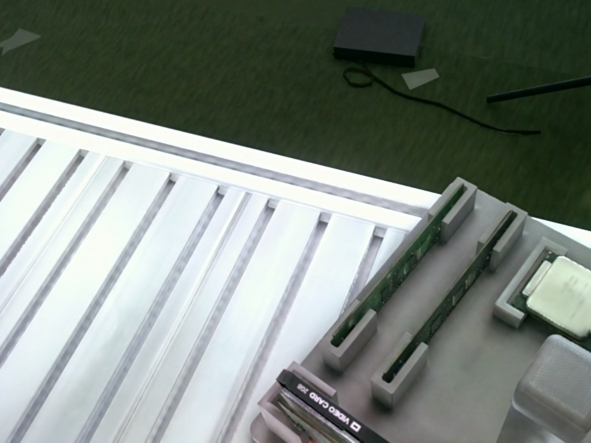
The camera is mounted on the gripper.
Q: Does a 10 cm opening suffice to grasp the dark grey rectangular slab across its width? Yes or no?
A: no
Q: Say which is nearer to the lens: the dark grey rectangular slab or the silver processor @ (561, 293).
A: silver processor
